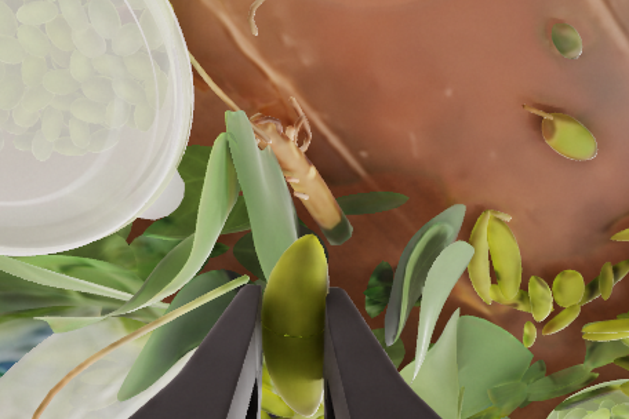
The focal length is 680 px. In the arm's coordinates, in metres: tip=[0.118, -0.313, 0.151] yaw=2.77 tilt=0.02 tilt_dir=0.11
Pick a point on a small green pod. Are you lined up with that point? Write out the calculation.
Small green pod: pixel (566, 134)
Going straight down, the gripper lands at: (304, 21)
Offset right in the picture ~ 0.098 m
Offset up in the picture ~ -0.041 m
Picture right, in the arm's axes = (cos(yaw), sin(yaw)) = (cos(2.77), sin(2.77)) = (-0.932, 0.363)
Picture up, in the arm's axes = (-sin(yaw), cos(yaw)) = (-0.363, -0.932)
Move = offset right * picture right + offset up * picture up = 0.098 * (-0.932, 0.363) + (-0.041) * (-0.363, -0.932) = (-0.076, 0.074) m
New position = tip + move = (0.118, -0.313) + (-0.076, 0.074) = (0.042, -0.239) m
Length of the move = sqrt((-0.076)**2 + 0.074**2) = 0.106 m
Lined up (within 0.02 m)? 0.106 >= 0.02, so no
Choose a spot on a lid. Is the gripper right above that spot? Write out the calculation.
Lid: pixel (4, 75)
Going straight down, the gripper lands at: (304, 21)
Offset right in the picture ~ -0.080 m
Offset up in the picture ~ 0.011 m, after correcting for the viewing angle (in raw pixels, the point is below the landing spot)
Picture right, in the arm's axes = (cos(yaw), sin(yaw)) = (cos(2.77), sin(2.77)) = (-0.932, 0.363)
Picture up, in the arm's axes = (-sin(yaw), cos(yaw)) = (-0.363, -0.932)
Move = offset right * picture right + offset up * picture up = -0.080 * (-0.932, 0.363) + 0.011 * (-0.363, -0.932) = (0.071, -0.039) m
New position = tip + move = (0.118, -0.313) + (0.071, -0.039) = (0.189, -0.352) m
Length of the move = sqrt(0.071**2 + (-0.039)**2) = 0.081 m
Lined up (within 0.02 m)? 0.081 >= 0.02, so no
